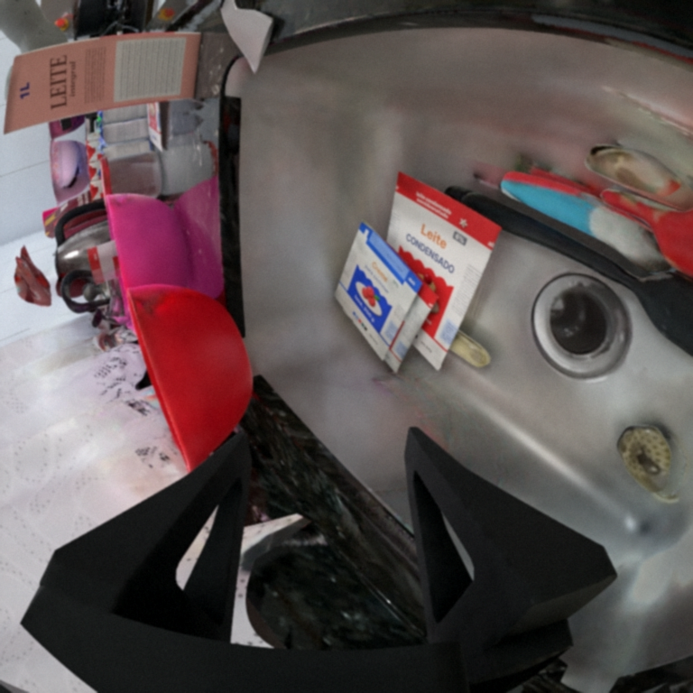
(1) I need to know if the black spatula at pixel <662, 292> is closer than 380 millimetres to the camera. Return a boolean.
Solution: true
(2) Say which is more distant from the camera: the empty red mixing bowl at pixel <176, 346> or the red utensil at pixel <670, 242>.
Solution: empty red mixing bowl
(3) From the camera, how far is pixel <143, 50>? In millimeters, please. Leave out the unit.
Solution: 194
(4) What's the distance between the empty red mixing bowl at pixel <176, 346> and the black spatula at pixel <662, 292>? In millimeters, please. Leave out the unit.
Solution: 375
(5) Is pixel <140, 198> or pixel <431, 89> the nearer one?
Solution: pixel <431, 89>
